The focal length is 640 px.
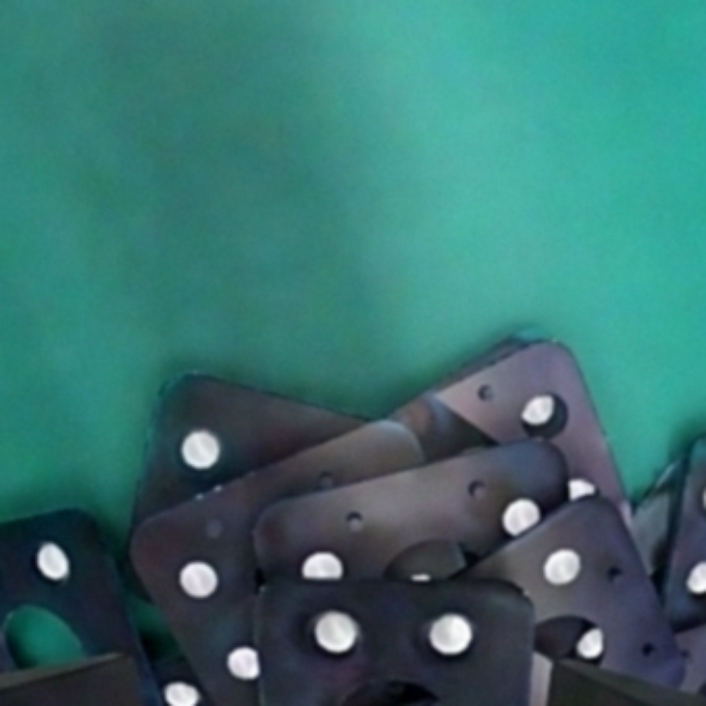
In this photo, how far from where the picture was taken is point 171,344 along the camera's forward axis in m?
0.111

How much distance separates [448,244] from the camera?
112 millimetres

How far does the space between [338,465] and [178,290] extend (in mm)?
41

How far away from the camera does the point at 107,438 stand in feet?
0.368

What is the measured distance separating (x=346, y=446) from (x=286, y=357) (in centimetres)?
1.9

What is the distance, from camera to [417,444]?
0.354 feet

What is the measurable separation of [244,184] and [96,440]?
53 mm

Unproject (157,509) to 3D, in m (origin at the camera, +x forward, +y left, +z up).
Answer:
(0.110, 0.036, -0.027)

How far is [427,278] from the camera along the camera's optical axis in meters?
0.112

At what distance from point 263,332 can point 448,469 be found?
0.130ft

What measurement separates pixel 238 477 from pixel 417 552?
0.034 metres

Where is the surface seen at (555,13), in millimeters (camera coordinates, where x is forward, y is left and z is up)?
(107, -35, 66)

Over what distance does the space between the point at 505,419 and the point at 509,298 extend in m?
0.022

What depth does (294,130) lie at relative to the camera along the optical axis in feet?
0.351

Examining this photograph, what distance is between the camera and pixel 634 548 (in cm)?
10.1

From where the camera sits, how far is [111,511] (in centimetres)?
11.4

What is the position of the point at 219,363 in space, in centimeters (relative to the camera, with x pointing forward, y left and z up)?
(11.2, 2.3, -0.1)

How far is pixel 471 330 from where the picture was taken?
0.375ft
